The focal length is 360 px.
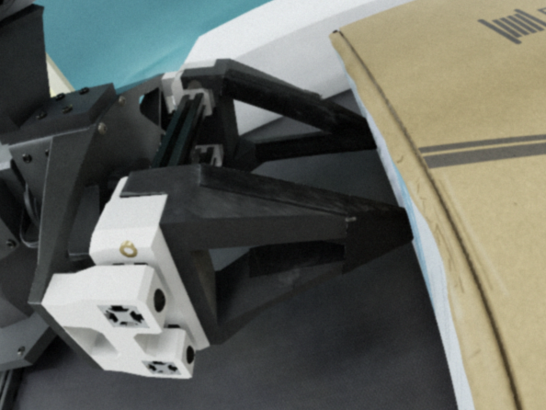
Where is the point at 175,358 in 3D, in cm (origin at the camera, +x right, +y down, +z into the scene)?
(-2.7, 4.3, 9.3)

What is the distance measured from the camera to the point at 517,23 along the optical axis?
106 mm

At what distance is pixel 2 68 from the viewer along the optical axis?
98 mm

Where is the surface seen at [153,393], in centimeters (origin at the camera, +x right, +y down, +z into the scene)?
(-6.0, 9.5, 15.9)

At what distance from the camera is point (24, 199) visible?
130 mm

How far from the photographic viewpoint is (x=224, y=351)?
0.161 m

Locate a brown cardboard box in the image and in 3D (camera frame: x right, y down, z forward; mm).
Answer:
(524, 140), at (59, -16, 70)

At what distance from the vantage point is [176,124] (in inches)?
5.44

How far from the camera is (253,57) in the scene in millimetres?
271

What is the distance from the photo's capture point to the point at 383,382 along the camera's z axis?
0.393ft

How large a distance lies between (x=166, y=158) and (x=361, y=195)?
4.48 inches

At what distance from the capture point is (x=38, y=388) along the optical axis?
197 mm

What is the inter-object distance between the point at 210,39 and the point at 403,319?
369mm

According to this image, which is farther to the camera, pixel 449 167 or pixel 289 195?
pixel 289 195

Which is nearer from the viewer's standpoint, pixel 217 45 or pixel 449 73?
pixel 449 73

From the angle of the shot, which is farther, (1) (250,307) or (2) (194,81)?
(2) (194,81)

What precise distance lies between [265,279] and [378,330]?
0.056 m

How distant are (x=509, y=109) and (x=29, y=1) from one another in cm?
17.0
